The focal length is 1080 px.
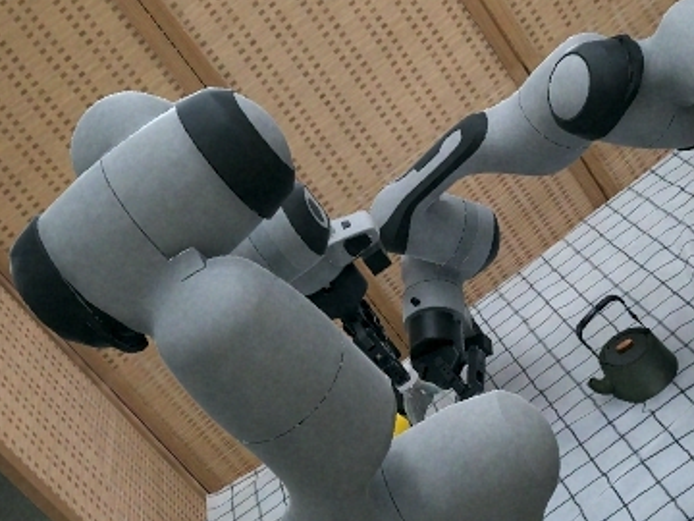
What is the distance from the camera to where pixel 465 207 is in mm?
1453

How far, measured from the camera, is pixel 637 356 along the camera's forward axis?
1.366 meters

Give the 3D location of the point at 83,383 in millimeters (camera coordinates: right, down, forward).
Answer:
(-478, 223, 1982)

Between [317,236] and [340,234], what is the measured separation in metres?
0.115

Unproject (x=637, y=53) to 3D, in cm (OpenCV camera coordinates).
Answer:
(29.1, -20.8, 107.2)

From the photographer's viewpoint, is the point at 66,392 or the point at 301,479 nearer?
the point at 301,479

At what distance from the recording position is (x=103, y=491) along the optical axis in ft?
5.791

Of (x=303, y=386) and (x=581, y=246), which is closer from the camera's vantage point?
(x=303, y=386)

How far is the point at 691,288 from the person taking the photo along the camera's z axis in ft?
4.899

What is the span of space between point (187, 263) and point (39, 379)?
3.866ft

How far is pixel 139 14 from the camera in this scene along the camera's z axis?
6.055 ft

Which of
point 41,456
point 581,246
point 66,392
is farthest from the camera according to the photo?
point 66,392

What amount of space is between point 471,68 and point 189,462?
3.076 feet

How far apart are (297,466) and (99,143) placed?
0.285m

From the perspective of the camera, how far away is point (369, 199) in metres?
2.029

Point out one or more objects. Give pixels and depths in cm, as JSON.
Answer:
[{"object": "dark green kettle", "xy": [652, 381], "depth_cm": 136.1}, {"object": "small dark green lid", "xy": [625, 350], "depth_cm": 138.4}]

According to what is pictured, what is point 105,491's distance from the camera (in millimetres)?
1771

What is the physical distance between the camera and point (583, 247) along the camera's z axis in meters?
1.761
